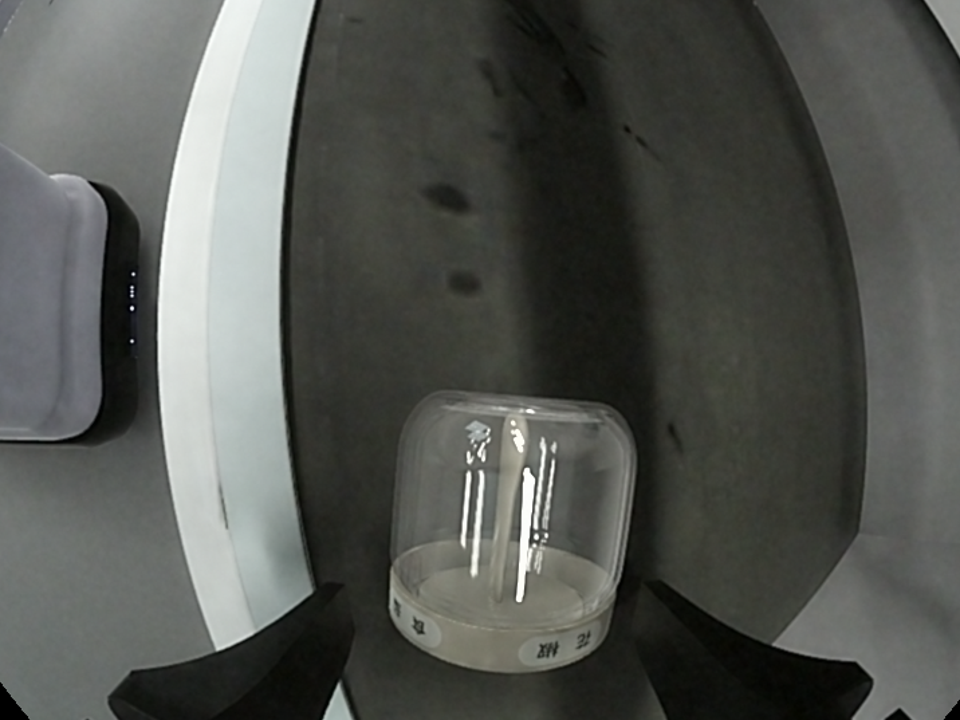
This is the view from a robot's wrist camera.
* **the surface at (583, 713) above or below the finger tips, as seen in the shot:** Below
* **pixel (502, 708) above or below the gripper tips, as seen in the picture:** Below
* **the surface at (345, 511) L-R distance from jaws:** Left by 5.8 centimetres
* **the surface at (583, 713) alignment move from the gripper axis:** Right by 6.0 centimetres; down by 16.9 centimetres
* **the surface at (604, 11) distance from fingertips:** 38.9 centimetres
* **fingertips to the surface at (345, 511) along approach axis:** 4.8 centimetres
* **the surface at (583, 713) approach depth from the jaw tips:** 7.1 centimetres
